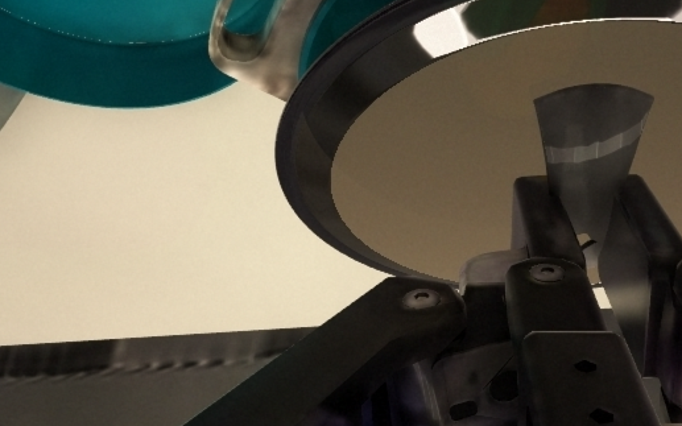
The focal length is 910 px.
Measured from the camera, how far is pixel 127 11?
28.7cm

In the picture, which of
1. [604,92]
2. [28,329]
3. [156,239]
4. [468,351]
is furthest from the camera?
[28,329]

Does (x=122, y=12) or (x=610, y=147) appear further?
(x=122, y=12)

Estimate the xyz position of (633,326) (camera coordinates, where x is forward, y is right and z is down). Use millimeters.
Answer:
(146, 48, 19)

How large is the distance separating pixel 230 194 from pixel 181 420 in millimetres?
363

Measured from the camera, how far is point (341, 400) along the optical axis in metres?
0.105

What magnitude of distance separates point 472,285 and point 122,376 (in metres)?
0.638

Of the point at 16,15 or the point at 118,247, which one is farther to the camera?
the point at 118,247

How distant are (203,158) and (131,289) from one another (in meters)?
0.120

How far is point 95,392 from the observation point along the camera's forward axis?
2.399 ft

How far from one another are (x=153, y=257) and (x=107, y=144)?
87 mm

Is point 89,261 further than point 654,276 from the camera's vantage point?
Yes

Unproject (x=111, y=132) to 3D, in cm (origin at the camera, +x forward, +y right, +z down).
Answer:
(34.4, -8.5, -3.0)

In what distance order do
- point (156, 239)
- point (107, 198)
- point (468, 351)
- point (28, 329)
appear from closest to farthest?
point (468, 351) < point (107, 198) < point (156, 239) < point (28, 329)

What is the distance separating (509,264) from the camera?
0.462 feet

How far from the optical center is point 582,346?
10.1 cm

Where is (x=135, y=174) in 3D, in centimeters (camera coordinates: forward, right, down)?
(36.7, -8.1, -1.5)

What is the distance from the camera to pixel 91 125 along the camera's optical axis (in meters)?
0.340

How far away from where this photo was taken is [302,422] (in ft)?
0.327

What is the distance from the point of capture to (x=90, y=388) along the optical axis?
0.734m

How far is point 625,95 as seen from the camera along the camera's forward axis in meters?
0.145

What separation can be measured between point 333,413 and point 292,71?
10.4 cm

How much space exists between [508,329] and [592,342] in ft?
0.075
